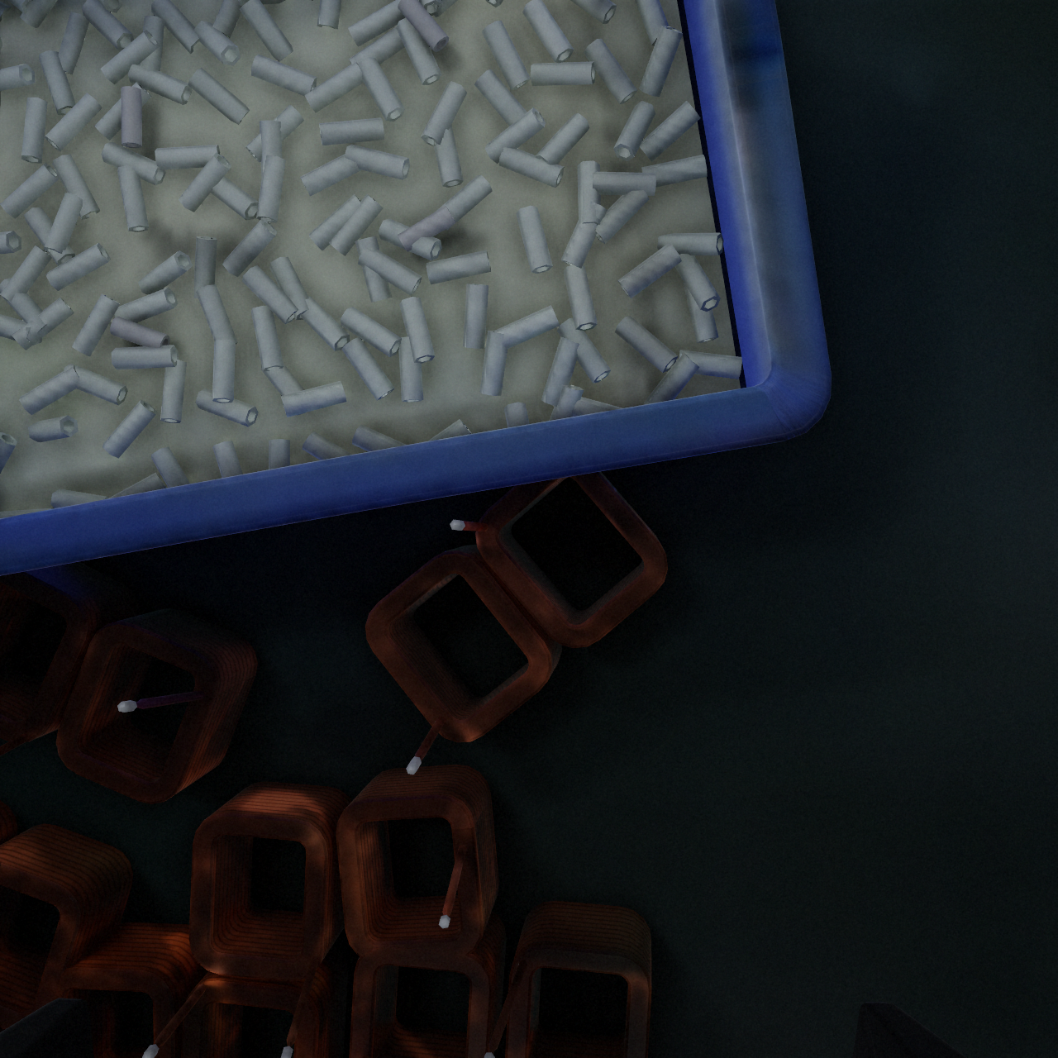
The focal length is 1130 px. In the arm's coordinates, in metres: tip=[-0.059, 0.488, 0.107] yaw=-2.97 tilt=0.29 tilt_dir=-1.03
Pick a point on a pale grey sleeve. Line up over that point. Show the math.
Pale grey sleeve: pixel (414, 17)
Where the gripper would land: (559, 762)
Gap right in the picture ≈ -0.026 m
Gap up in the picture ≈ 0.126 m
Picture right, in the arm's axes = (cos(yaw), sin(yaw)) = (cos(-2.97), sin(-2.97)) = (-0.985, -0.171)
Picture up, in the arm's axes = (-sin(yaw), cos(yaw)) = (0.171, -0.985)
Move = gap right * picture right + gap up * picture up = -0.026 * (-0.985, -0.171) + 0.126 * (0.171, -0.985) = (0.047, -0.120) m
New position = tip + move = (-0.059, 0.488) + (0.047, -0.120) = (-0.012, 0.368) m
Length of the move = sqrt(0.047^2 + (-0.120)^2) = 0.129 m
Lined up already (within 0.02 m)? 0.129 >= 0.02, so no
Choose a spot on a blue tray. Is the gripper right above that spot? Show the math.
Blue tray: pixel (779, 257)
Where the gripper would land: (559, 762)
Gap right in the picture ≈ 0.030 m
Gap up in the picture ≈ 0.087 m
Picture right, in the arm's axes = (cos(yaw), sin(yaw)) = (cos(-2.97), sin(-2.97)) = (-0.985, -0.171)
Picture up, in the arm's axes = (-sin(yaw), cos(yaw)) = (0.171, -0.985)
Move = gap right * picture right + gap up * picture up = 0.030 * (-0.985, -0.171) + 0.087 * (0.171, -0.985) = (-0.015, -0.091) m
New position = tip + move = (-0.059, 0.488) + (-0.015, -0.091) = (-0.074, 0.397) m
Length of the move = sqrt((-0.015)^2 + (-0.091)^2) = 0.092 m
Lined up (within 0.02 m)? 0.092 >= 0.02, so no
